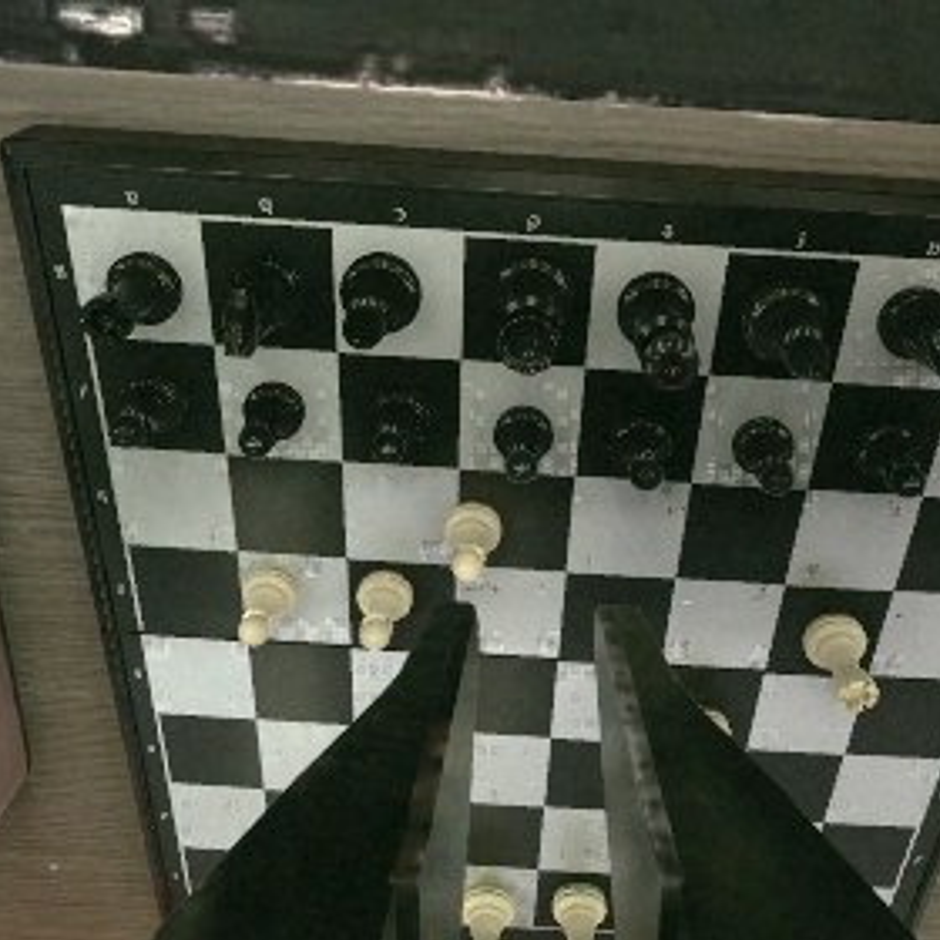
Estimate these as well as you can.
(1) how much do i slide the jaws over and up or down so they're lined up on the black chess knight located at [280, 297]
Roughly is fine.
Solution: Jog 6 cm left and 5 cm up.
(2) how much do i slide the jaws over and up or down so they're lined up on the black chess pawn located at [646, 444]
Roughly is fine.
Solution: Jog 3 cm right and 2 cm up.
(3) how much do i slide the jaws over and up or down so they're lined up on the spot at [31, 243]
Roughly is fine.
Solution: Jog 12 cm left and 6 cm up.
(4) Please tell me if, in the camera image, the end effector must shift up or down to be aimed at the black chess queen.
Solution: Camera frame says up.
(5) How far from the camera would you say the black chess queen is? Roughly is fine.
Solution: About 22 cm from the camera.
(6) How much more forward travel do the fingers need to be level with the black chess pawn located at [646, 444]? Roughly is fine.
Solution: The black chess pawn located at [646, 444] is 9 cm ahead.
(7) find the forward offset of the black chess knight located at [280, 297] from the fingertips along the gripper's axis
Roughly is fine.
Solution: 9 cm forward.
